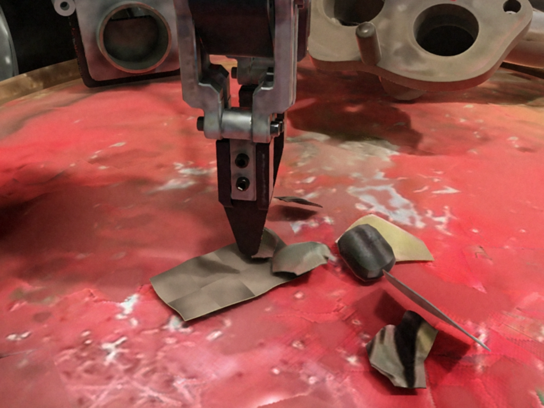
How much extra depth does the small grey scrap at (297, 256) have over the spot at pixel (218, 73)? approximately 5.8 centimeters
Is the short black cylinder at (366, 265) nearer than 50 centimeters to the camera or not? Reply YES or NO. YES
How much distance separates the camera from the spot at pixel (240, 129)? approximately 19.9 centimeters
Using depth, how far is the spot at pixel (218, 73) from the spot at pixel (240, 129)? approximately 2.2 centimeters
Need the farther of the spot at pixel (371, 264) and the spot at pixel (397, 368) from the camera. the spot at pixel (371, 264)
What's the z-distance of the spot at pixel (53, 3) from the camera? approximately 45.8 centimeters
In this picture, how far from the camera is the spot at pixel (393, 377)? approximately 21.3 centimeters
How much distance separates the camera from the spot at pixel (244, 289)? approximately 25.5 centimeters
